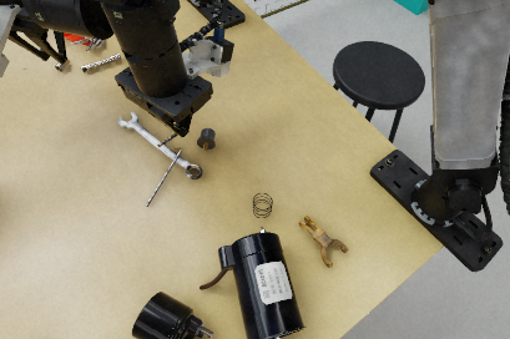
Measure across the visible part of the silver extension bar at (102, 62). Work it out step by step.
Real span ≈ 6.7 cm
Endpoints: (82, 69), (120, 56)
Span in pixels = √((120 − 82)² + (69 − 56)²) = 40 px
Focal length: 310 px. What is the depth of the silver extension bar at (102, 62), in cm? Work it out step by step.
Depth = focal length × real span ÷ span in pixels = 310 × 6.7 ÷ 40 = 51.9 cm
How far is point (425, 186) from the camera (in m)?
0.423
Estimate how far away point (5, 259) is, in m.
0.376
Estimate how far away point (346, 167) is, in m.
0.488
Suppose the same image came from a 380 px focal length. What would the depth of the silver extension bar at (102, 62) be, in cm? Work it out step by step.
Depth = focal length × real span ÷ span in pixels = 380 × 6.7 ÷ 40 = 63.6 cm
